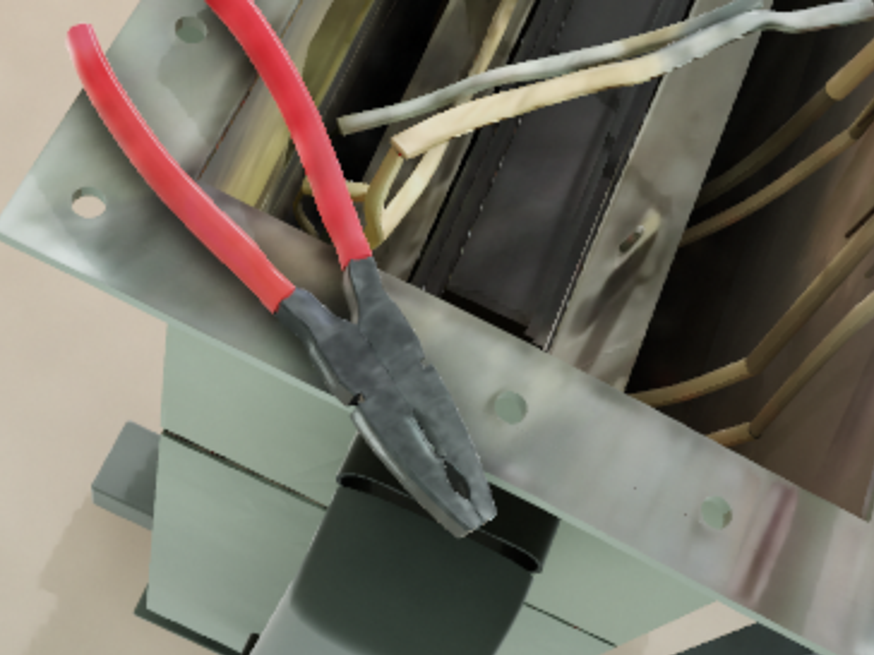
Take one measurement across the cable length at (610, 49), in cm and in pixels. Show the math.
Physical size ≈ 17.8 cm
Edge pixels: (391, 112), (763, 6)
Apparent size = √((763 − 391)² + (112 − 6)²) = 387 px
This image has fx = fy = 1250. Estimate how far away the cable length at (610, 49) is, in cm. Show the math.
Distance from the camera = focal length × physical size ÷ apparent size = 1250 × 17.8 ÷ 387 = 57.5 cm
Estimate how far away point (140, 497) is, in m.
1.127
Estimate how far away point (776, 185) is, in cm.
64.0
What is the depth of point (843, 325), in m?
0.495
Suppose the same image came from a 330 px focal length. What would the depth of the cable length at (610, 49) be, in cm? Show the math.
Distance from the camera = focal length × physical size ÷ apparent size = 330 × 17.8 ÷ 387 = 15.2 cm
